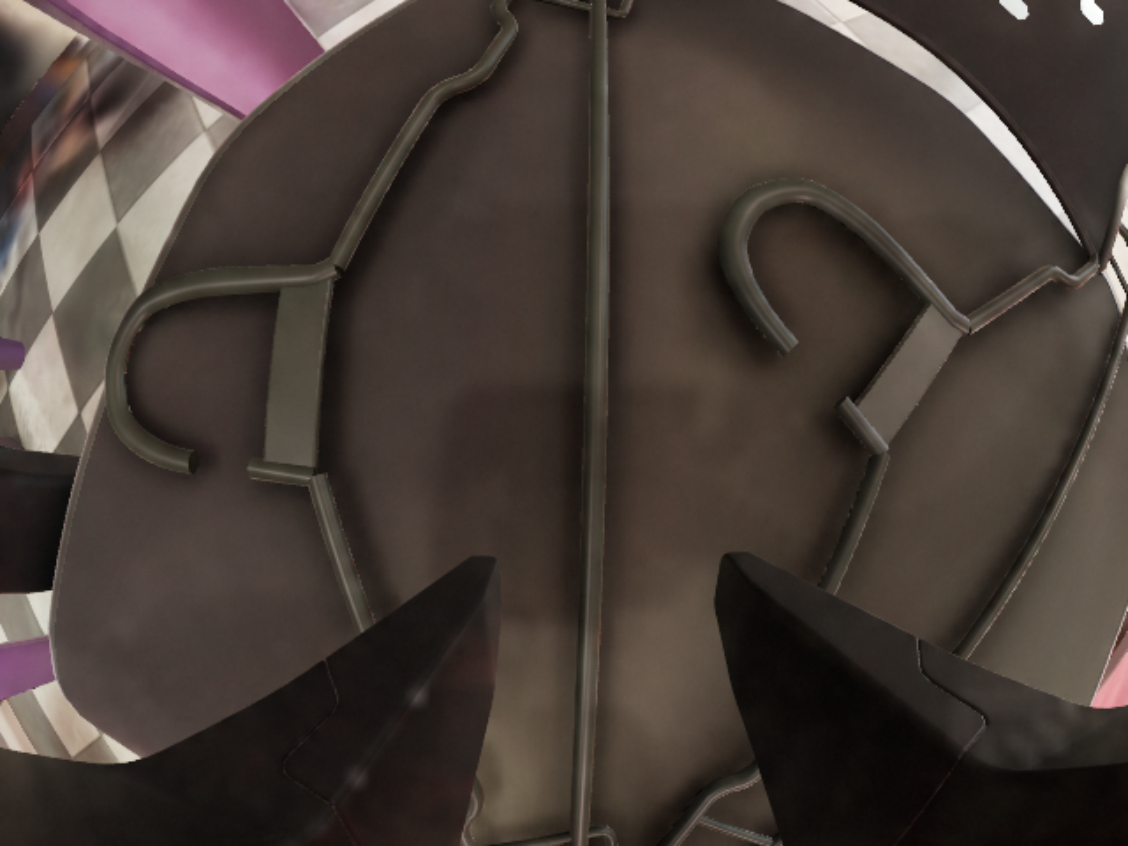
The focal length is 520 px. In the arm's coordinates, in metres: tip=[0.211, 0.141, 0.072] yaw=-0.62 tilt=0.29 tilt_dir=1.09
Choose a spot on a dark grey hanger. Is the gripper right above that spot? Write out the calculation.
Dark grey hanger: at (873, 423)
Spot straight below the gripper: (600, 522)
Gap right in the picture ≈ 0.083 m
Gap up in the picture ≈ 0.026 m
Picture right, in the arm's axes = (cos(yaw), sin(yaw)) = (cos(-0.62), sin(-0.62)) = (0.814, -0.581)
Picture up, in the arm's axes = (-sin(yaw), cos(yaw)) = (0.581, 0.814)
Move = gap right * picture right + gap up * picture up = 0.083 * (0.814, -0.581) + 0.026 * (0.581, 0.814) = (0.083, -0.027) m
Target = tip + move = (0.211, 0.141) + (0.083, -0.027) = (0.294, 0.114) m
Length of the move = sqrt(0.083^2 + (-0.027)^2) = 0.087 m
Lined up (within 0.02 m)? 0.087 >= 0.02, so no
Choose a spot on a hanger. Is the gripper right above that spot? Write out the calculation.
Hanger: at (307, 344)
Spot straight below the gripper: (600, 522)
Gap right in the picture ≈ -0.081 m
Gap up in the picture ≈ 0.049 m
Picture right, in the arm's axes = (cos(yaw), sin(yaw)) = (cos(-0.62), sin(-0.62)) = (0.814, -0.581)
Picture up, in the arm's axes = (-sin(yaw), cos(yaw)) = (0.581, 0.814)
Move = gap right * picture right + gap up * picture up = -0.081 * (0.814, -0.581) + 0.049 * (0.581, 0.814) = (-0.037, 0.087) m
Target = tip + move = (0.211, 0.141) + (-0.037, 0.087) = (0.174, 0.228) m
Length of the move = sqrt((-0.037)^2 + 0.087^2) = 0.095 m
Lined up (within 0.02 m)? 0.095 >= 0.02, so no
